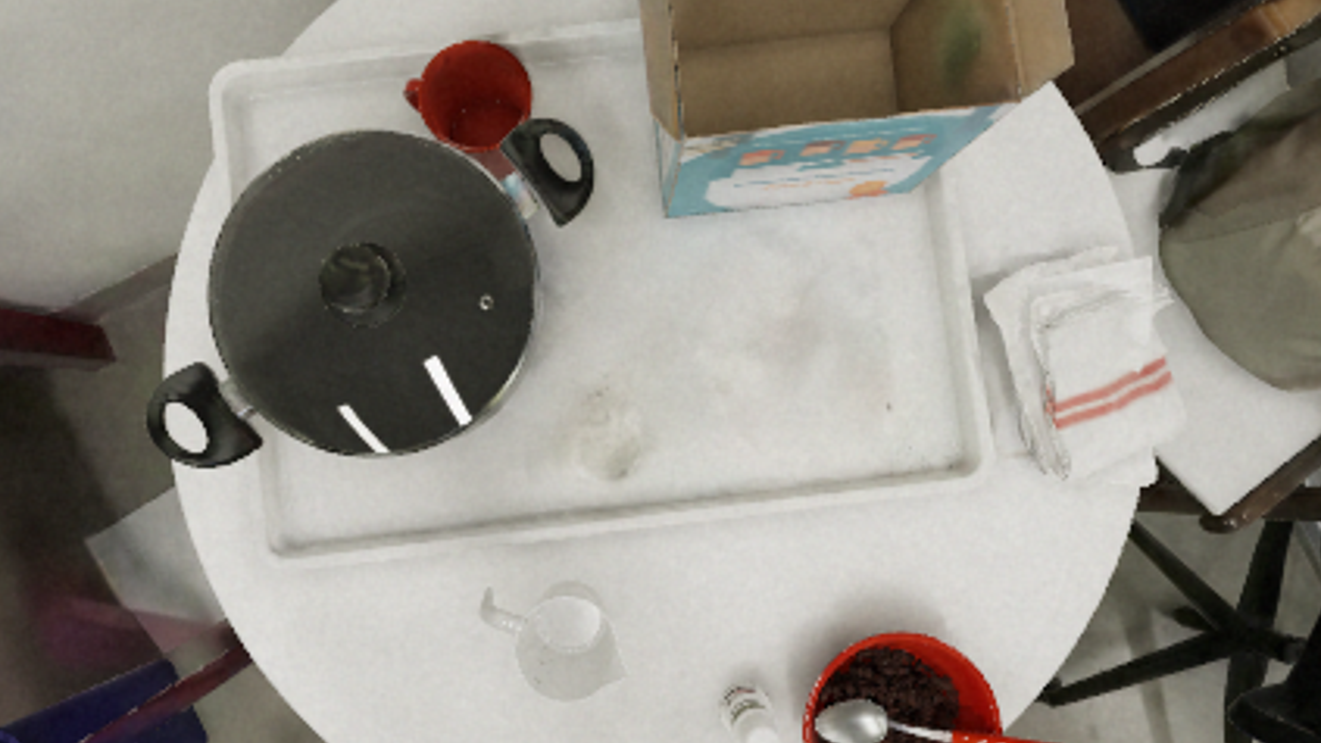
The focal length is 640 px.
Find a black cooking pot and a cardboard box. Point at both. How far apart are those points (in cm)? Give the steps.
Black cooking pot: pixel (213, 401), depth ~ 47.7 cm
Cardboard box: pixel (741, 73), depth ~ 59.8 cm
Difference across the image ~ 51.5 cm
Depth difference = 59.8 - 47.7 = 12.1 cm
Total distance = sqrt(difference across the image**2 + depth difference**2) = sqrt(51.5**2 + 12.1**2) = 52.9 cm
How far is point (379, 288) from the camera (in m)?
0.433
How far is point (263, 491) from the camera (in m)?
0.557
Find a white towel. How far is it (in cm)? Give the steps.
Pixel: (1103, 410)
Edge pixels: (1051, 262), (1122, 458)
Apparent size = sqrt((1122 - 1051)**2 + (458 - 262)**2) = 208 px
Real size ~ 18.1 cm
Distance from the camera = focal length * real size / apparent size = 640 * 18.1 / 208 = 55.7 cm
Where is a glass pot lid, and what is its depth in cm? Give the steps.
Pixel: (438, 285)
Edge pixels: (206, 293), (540, 293)
Apparent size = 540 - 206 = 334 px
Real size ~ 24.5 cm
Distance from the camera = focal length * real size / apparent size = 640 * 24.5 / 334 = 46.9 cm
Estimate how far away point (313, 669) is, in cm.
57.9
